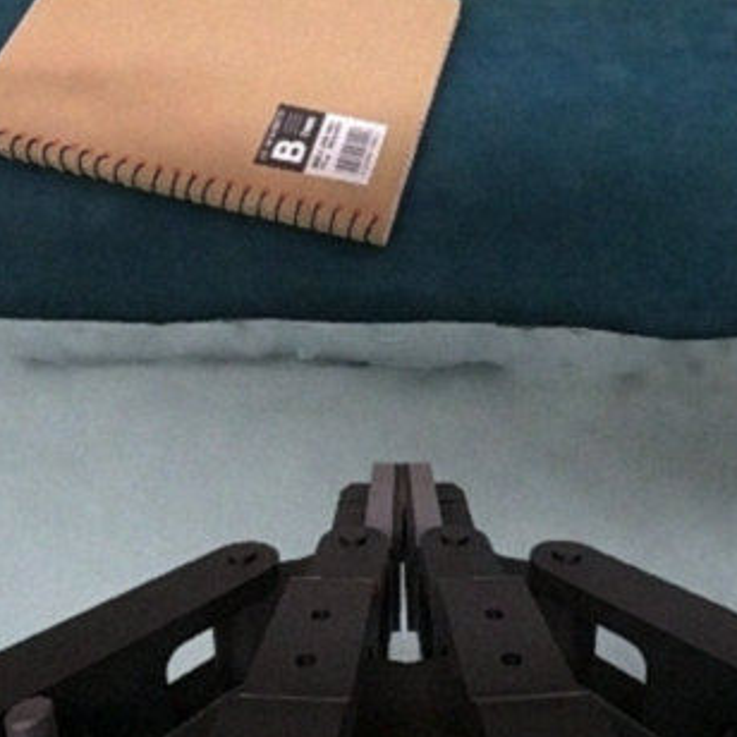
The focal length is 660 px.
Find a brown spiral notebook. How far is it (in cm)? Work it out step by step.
Location: (329, 77)
Endpoints: (16, 27), (423, 122)
Apparent span = sqrt((423 - 16)**2 + (122 - 27)**2) = 418 px
True span ~ 21.0 cm
Distance = focal length * true span / apparent span = 660 * 21.0 / 418 = 33.2 cm
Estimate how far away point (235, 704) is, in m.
0.066
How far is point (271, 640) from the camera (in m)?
0.080
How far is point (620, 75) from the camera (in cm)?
33.4
